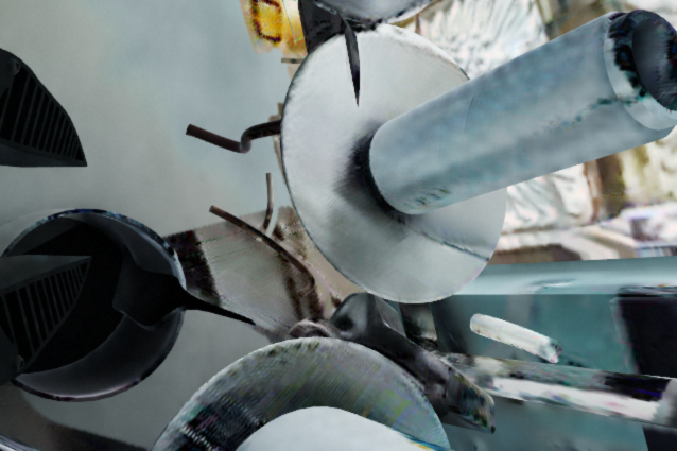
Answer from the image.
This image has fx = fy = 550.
### What lateral and vertical jog brings the TCP onto the line toward the spot at [202, 305] in centimeters? Return JSON. Positive means right and up.
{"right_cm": 4.3, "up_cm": -3.4}

### left/right + up/down from the tool axis to the spot at [452, 94]
(Unit: centimeters) Return JSON. Use signs: + is right and up.
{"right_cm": 13.1, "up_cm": 4.0}

### How far is the spot at [452, 94] in front of your fingers, counting only the direction they point in centimeters? Return JSON.
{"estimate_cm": 2.9}

### Current distance from fingertips to the spot at [125, 272] in centimeters? Return JSON.
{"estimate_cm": 8.2}

### What is the remaining forward travel for the fingers to reach the spot at [202, 305] in centimeters? Return JSON.
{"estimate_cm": 2.7}

